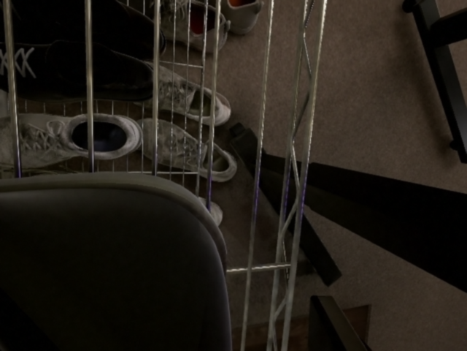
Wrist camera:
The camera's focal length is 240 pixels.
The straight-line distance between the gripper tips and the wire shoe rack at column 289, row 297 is four inches.
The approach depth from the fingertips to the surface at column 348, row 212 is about ten inches.
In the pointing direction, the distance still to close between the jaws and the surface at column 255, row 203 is three inches.
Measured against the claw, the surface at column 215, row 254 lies left.
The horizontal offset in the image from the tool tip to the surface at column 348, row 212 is six inches right.
